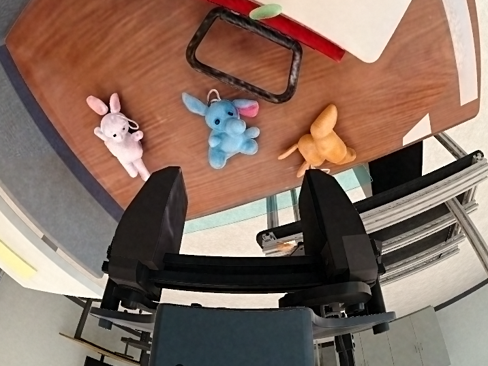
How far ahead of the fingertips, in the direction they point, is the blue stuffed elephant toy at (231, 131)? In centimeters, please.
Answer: 11.0
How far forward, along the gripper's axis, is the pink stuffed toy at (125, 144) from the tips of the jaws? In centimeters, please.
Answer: 12.8
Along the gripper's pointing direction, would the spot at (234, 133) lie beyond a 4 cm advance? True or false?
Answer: true
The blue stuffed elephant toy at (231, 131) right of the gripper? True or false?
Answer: false
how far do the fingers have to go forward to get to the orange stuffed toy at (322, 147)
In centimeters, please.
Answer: 12.3
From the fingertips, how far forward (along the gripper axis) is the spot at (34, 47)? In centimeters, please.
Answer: 17.2
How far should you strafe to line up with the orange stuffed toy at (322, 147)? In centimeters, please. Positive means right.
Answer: +7.9
